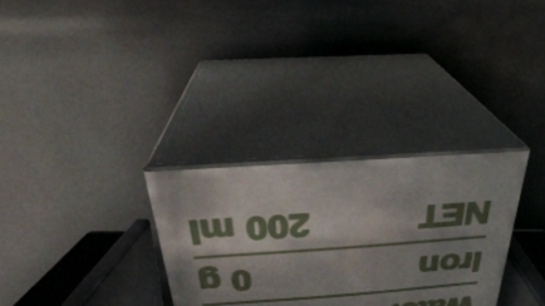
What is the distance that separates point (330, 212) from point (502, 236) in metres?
0.019

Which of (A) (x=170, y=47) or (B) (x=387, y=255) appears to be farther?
(A) (x=170, y=47)

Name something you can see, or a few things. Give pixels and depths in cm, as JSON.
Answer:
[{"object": "white milk box", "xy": [381, 191], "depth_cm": 4.5}]

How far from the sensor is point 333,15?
2.93 inches

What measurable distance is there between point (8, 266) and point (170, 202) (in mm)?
57

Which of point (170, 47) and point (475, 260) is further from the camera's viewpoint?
point (170, 47)

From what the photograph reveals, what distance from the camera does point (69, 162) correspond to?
3.23 inches

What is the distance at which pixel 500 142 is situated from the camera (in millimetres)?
45

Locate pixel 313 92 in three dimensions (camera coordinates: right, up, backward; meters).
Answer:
(0.005, 0.008, -0.061)

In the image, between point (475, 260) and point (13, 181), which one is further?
point (13, 181)

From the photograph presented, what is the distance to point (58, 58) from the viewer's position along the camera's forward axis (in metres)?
0.075

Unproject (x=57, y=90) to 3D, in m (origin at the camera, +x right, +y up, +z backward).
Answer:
(-0.032, 0.009, -0.077)

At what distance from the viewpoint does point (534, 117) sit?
0.222 feet

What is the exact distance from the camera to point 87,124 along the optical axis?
0.080 metres

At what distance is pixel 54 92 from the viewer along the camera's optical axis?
77 mm

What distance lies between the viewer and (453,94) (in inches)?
2.27

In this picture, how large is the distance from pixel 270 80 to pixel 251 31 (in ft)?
0.044

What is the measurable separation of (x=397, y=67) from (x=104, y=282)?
49mm
